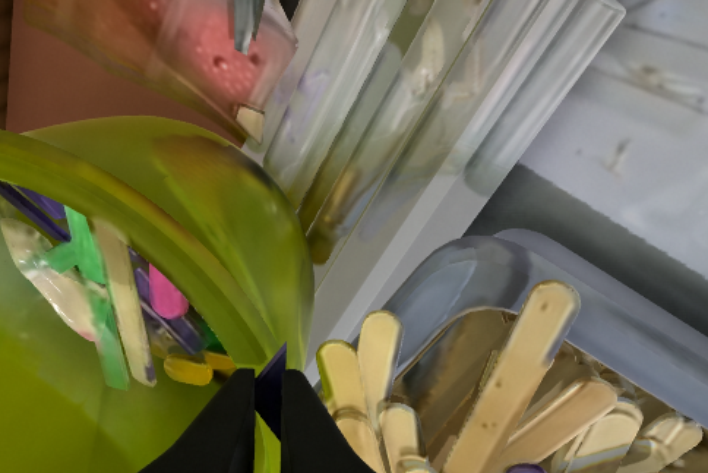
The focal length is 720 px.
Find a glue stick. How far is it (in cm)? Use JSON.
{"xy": [427, 148], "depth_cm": 17.9}
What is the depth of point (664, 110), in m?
0.175
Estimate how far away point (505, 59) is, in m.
0.163
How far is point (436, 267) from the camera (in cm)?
15.6
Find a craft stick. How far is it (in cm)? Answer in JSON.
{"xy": [414, 453], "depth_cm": 16.7}
